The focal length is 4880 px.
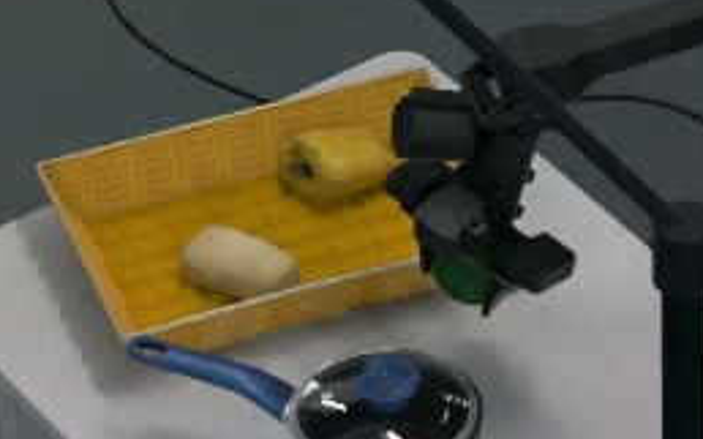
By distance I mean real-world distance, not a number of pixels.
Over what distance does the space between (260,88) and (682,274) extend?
270.0 centimetres

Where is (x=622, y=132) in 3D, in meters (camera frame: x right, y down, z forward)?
(0.335, -0.108, 6.032)

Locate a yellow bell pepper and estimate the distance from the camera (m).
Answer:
(309, 159), 4.729 m

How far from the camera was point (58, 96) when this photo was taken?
20.131 ft

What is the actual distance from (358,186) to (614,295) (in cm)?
28.3

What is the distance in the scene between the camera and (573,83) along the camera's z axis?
4.33 metres

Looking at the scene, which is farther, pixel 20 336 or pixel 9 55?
pixel 9 55

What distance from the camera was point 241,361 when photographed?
4.59 meters

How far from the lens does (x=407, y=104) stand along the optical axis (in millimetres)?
4344

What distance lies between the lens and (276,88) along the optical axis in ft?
20.11

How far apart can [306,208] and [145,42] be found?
4.868 ft

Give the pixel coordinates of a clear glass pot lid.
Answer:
[350, 399]

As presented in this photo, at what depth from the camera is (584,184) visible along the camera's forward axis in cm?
595.8

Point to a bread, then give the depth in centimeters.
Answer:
[230,271], 463.1 centimeters

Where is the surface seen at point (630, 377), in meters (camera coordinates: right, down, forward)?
(0.260, 0.147, 4.551)

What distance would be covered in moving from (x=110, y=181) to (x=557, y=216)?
436 mm

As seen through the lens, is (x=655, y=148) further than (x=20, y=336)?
Yes

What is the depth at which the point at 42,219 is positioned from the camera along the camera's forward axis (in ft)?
15.64

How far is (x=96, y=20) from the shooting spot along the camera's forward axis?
6.25 m
